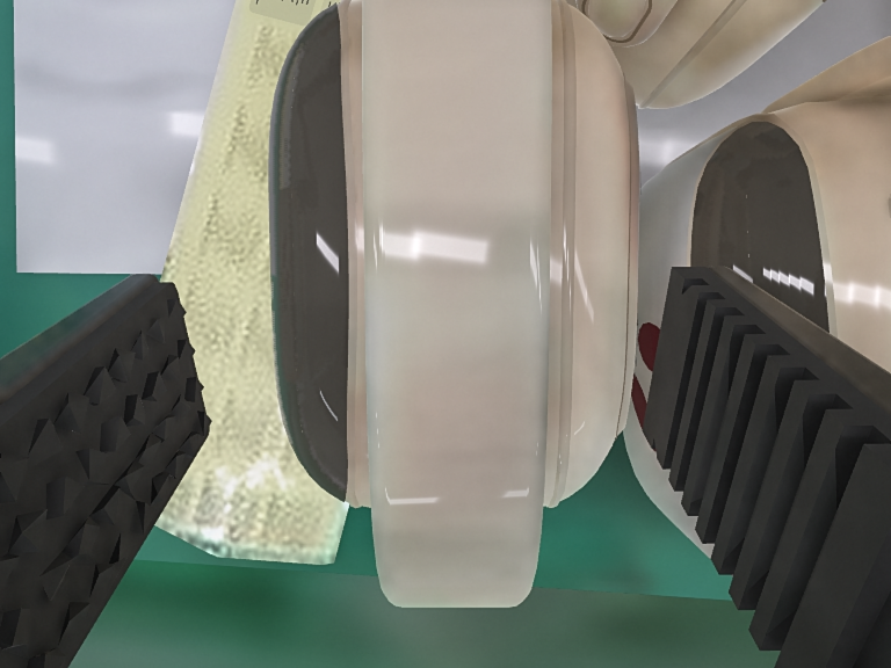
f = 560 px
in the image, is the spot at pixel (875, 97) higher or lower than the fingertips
The spot at pixel (875, 97) is higher in the image.
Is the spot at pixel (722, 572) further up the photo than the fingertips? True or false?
False.
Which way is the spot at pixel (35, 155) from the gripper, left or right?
Left, no doubt.
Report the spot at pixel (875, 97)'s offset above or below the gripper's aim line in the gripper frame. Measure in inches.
Shift 1.1in up to line up.
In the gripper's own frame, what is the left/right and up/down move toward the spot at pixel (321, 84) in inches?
Shift 0.8in left and 1.2in up.
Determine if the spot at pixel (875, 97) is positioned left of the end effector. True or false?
false
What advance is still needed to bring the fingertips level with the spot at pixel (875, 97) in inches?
1.9in or so.
